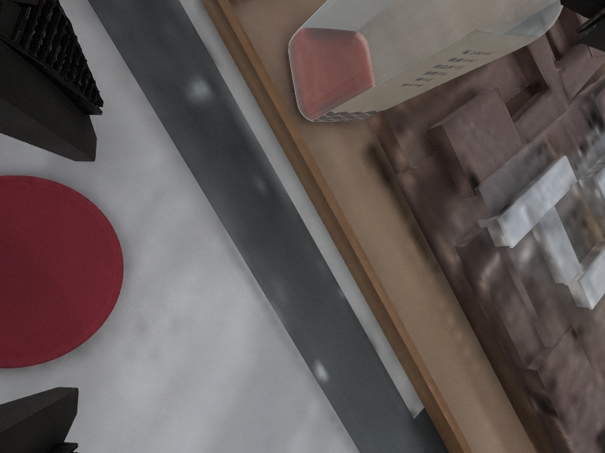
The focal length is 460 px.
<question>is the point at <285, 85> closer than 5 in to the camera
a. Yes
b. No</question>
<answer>b. No</answer>
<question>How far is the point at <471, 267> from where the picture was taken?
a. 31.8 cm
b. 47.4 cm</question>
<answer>a. 31.8 cm</answer>
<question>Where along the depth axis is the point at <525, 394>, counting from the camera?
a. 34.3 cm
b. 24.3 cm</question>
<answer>a. 34.3 cm</answer>
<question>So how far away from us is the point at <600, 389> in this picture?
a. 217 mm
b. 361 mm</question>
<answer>b. 361 mm</answer>
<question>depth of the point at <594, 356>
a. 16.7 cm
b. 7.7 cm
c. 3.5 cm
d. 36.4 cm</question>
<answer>d. 36.4 cm</answer>
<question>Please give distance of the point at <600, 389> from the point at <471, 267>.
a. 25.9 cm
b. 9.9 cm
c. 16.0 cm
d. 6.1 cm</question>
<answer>c. 16.0 cm</answer>
